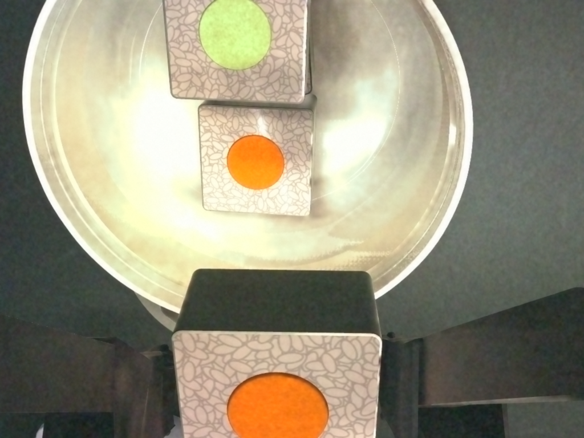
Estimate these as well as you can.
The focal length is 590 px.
depth to the point at <9, 29> (centimetres): 20.5
the point at <362, 222> observed depth (centimetres): 20.6
farther from lens, the point at <446, 52> or the point at <112, 397>: point at <446, 52>
the point at <43, 138> observed depth (centimetres): 16.2
camera range to the point at <9, 166> (centimetres): 23.0
distance camera to the point at <502, 215> (centimetres): 21.9
